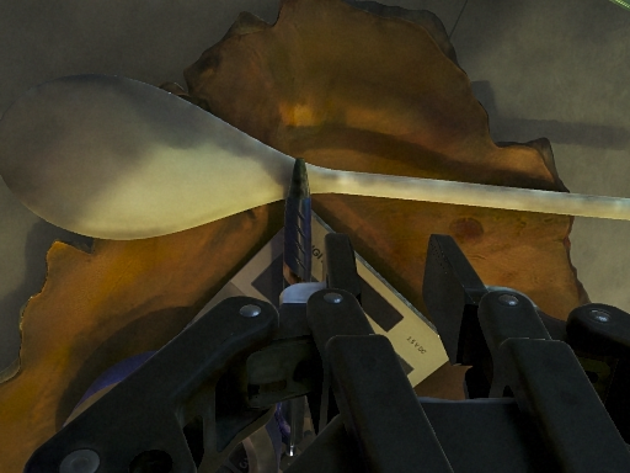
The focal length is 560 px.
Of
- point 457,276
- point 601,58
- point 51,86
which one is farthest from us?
point 601,58

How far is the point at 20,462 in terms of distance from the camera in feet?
0.830

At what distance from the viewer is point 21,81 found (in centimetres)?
25.0

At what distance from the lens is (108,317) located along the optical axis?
9.74 inches

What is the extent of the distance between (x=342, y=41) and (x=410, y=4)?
0.063 metres

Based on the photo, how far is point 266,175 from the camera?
21.8cm

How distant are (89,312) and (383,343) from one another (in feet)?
0.586

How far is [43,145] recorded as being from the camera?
0.211 m

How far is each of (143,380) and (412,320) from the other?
175 mm

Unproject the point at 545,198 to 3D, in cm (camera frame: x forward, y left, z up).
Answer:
(23.0, -9.4, 1.5)

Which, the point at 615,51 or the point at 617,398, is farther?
the point at 615,51

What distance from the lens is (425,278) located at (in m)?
0.172

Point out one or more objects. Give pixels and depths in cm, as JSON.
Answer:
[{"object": "wooden spoon", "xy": [63, 159], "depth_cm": 21.3}, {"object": "pen", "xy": [294, 248], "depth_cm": 21.9}]

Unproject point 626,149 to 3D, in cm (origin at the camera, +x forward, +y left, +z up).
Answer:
(30.2, -16.8, 4.7)

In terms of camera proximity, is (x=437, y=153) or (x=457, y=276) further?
(x=437, y=153)

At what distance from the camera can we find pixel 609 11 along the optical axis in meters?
0.285

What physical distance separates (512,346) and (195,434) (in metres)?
0.060

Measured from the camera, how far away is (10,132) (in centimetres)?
20.7
